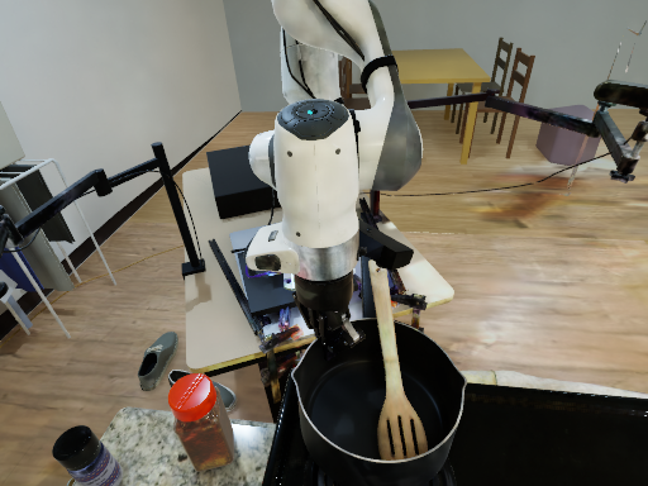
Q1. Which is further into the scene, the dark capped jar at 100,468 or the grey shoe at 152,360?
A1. The grey shoe

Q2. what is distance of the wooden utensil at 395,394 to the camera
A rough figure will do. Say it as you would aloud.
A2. Forty-nine centimetres

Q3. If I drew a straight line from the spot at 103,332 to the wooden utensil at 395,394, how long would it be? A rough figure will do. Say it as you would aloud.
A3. One hundred eighty-nine centimetres

